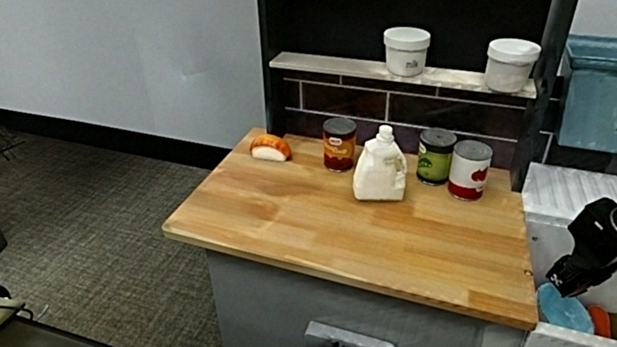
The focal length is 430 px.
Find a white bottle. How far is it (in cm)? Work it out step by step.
Position in the image: (374, 170)
Edge pixels: (356, 168), (406, 173)
Apparent span = √((406 − 356)² + (173 − 168)²) = 50 px
Actual span ≈ 6.0 cm
Distance from the camera = focal length × actual span / apparent span = 430 × 6.0 / 50 = 51.6 cm
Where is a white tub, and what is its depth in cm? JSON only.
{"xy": [502, 68], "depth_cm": 47.0}
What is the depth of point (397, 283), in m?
0.420
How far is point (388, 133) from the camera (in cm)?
49.3
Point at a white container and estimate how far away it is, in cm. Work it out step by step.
Position in the image: (415, 46)
Edge pixels: (386, 52), (426, 52)
Apparent span = 426 − 386 = 40 px
Actual span ≈ 4.7 cm
Distance from the camera = focal length × actual span / apparent span = 430 × 4.7 / 40 = 50.5 cm
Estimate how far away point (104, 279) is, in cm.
114.7
